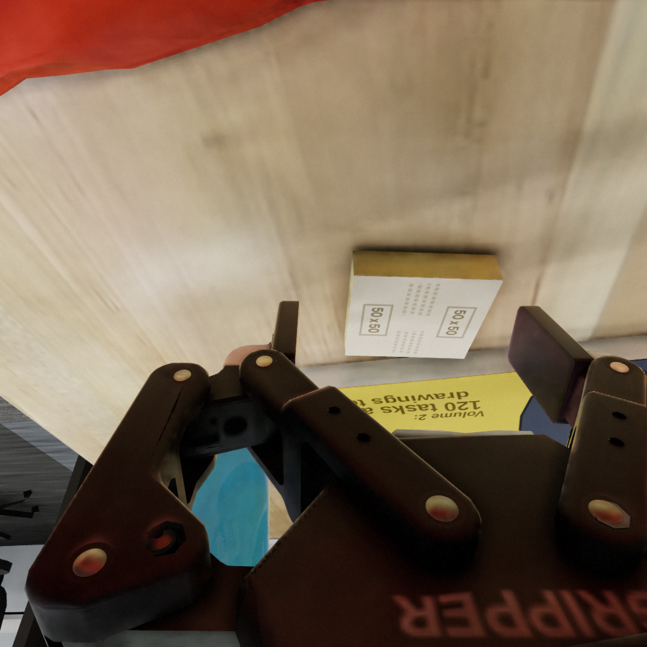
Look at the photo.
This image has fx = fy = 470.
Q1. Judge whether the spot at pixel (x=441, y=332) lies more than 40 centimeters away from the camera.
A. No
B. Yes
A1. A. No

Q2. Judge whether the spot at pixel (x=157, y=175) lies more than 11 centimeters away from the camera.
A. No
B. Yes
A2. B. Yes

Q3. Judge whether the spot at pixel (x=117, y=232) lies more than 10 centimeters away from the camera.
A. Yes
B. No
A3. A. Yes

